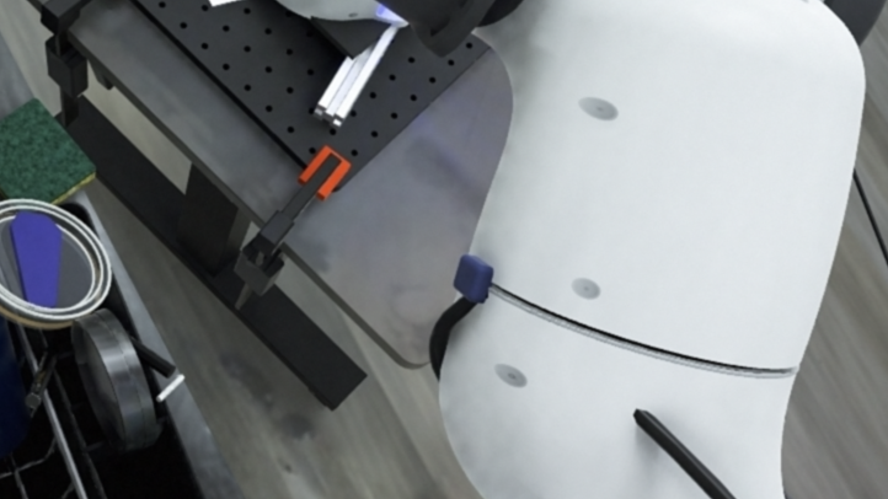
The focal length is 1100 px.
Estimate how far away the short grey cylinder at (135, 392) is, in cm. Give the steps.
True size: about 8.5 cm
Edges: (100, 309), (156, 440)
Apparent size = sqrt((156 - 100)^2 + (440 - 309)^2) = 142 px
Depth = focal length * true size / apparent size = 1100 * 8.5 / 142 = 65.8 cm
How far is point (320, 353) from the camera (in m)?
1.614
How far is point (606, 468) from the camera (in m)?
0.321
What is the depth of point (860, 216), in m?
1.964
